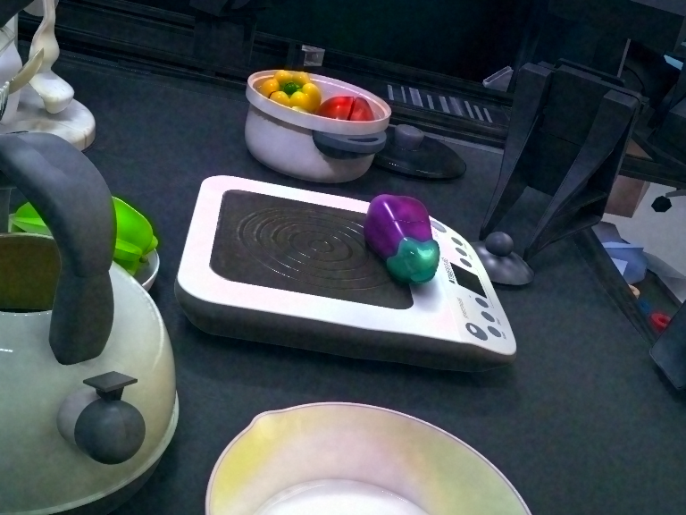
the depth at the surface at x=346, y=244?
46.2 cm

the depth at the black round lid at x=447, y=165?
69.8 cm

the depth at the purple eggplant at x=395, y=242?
43.1 cm

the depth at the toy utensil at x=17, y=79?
44.1 cm

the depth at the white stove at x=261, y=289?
39.6 cm

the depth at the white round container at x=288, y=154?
60.1 cm

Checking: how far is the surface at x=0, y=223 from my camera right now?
31.3 cm

